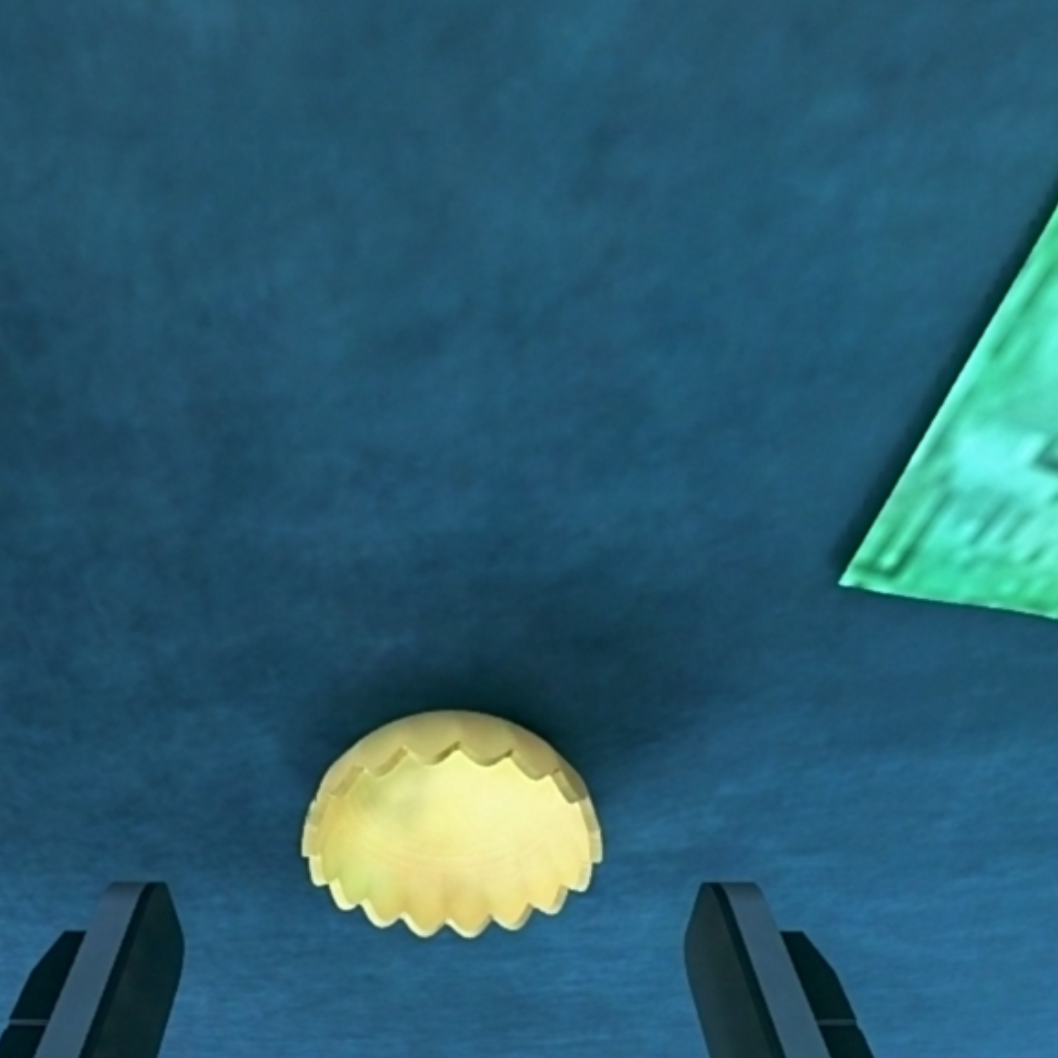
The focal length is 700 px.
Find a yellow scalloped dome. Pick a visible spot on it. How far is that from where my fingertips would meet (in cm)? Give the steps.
Where the fingertips would meet: at (433, 893), depth ≈ 10.6 cm
Yellow scalloped dome: at (500, 822), depth ≈ 12.8 cm
Forward = object depth − fingertip depth = 12.8 − 10.6 = 2.2 cm
Right of the fingertips ≈ 1.2 cm
Down from the fingertips ≈ 0.0 cm
Distance = √(forward² + right² + down²) = √(2.2² + 1.2² + 0.0²) = 2.5 cm
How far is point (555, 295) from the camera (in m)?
0.088
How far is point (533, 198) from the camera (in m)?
0.082
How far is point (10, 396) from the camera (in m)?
0.094
